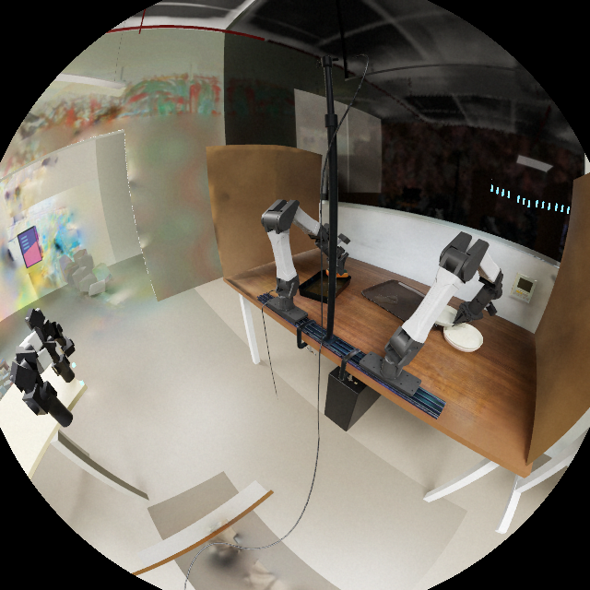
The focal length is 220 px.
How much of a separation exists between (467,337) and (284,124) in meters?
2.01

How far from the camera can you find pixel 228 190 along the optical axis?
1103 millimetres

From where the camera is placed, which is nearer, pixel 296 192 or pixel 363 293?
pixel 363 293

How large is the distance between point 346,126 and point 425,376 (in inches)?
58.55

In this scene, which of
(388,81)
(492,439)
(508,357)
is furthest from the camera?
(388,81)

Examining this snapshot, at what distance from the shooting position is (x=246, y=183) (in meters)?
1.15

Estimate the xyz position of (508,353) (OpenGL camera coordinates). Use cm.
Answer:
(89.2, -24.5, -60.2)

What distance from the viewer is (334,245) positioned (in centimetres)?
58.6

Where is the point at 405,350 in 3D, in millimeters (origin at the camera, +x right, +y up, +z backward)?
(283, -143, -513)

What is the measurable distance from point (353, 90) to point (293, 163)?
2.216ft

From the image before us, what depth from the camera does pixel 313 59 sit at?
1.00 metres

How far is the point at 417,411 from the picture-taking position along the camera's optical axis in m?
0.50

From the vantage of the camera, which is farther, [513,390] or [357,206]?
[357,206]

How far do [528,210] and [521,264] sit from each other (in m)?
0.26

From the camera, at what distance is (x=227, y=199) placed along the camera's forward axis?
3.694 feet

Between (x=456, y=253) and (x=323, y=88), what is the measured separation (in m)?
1.55

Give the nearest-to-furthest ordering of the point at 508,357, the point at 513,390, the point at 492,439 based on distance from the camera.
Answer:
the point at 492,439, the point at 513,390, the point at 508,357

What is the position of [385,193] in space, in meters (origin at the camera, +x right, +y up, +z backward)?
(0.549, 0.616, -1.174)

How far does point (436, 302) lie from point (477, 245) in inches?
7.30

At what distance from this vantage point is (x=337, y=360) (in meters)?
0.71

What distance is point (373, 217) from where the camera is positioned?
1.27 m

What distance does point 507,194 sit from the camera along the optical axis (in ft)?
2.06

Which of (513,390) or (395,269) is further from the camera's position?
(395,269)
